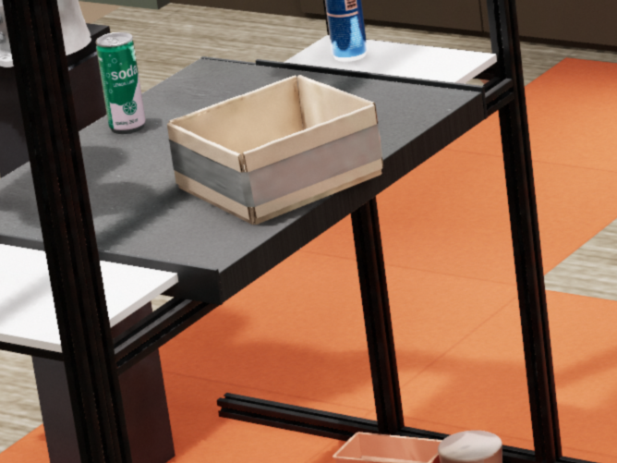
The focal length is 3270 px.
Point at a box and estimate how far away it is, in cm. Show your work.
Position in the image: (238, 166)
Edges: (178, 185), (376, 113)
Size in the image = √((376 − 178)² + (185 − 113)²) = 211 px
Real size ≈ 28.3 cm
Distance = focal length × real size / size in the image = 3270 × 28.3 / 211 = 438.6 cm
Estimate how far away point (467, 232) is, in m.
5.886
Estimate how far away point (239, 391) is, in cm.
540.1
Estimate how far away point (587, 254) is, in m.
5.732
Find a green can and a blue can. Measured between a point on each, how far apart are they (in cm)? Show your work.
Green can: pixel (127, 92), depth ≈ 454.7 cm
Blue can: pixel (352, 41), depth ≈ 473.3 cm
Difference in the image plane ≈ 32.7 cm
Depth difference = 473.3 − 454.7 = 18.6 cm
Total distance = √(difference in the image plane² + depth difference²) = √(32.7² + 18.6²) = 37.6 cm
